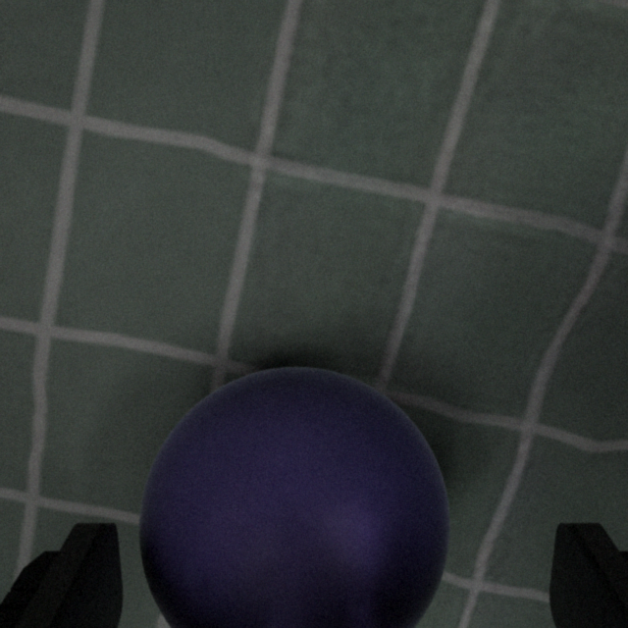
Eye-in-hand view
Query: The point at 364,386 within 0.5 inches of the fingers' ends?
Result: No
